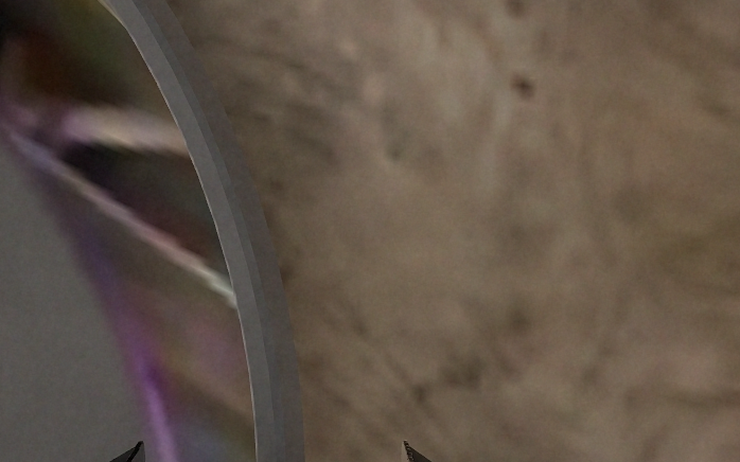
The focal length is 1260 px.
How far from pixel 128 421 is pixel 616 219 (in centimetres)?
10.8

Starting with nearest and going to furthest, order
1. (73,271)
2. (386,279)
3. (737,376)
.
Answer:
(737,376), (386,279), (73,271)

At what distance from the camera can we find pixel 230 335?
0.24 meters

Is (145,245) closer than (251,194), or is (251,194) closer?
(251,194)

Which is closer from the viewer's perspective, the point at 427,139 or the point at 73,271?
the point at 427,139

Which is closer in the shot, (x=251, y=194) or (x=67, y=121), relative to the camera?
(x=251, y=194)

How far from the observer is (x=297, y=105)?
0.764 ft

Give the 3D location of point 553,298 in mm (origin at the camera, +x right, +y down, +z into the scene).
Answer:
(32, 12, 218)

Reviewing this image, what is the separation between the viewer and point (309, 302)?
0.24 m

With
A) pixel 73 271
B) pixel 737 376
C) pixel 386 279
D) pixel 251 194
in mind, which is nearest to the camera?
pixel 251 194

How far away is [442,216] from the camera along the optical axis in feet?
0.74

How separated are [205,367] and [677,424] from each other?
90 millimetres

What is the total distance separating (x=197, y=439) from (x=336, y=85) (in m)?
0.08

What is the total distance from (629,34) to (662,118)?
0.048 feet

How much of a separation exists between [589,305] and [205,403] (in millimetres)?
79

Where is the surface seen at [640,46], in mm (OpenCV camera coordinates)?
(44, -30, 206)

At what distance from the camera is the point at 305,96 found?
232 millimetres

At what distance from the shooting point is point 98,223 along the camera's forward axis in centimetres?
25.0

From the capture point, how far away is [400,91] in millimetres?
224

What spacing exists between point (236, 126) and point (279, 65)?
15 mm

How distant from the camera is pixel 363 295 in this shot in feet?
0.77

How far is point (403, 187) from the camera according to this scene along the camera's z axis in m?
0.23

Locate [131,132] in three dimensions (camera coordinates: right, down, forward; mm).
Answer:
(-46, -19, 243)
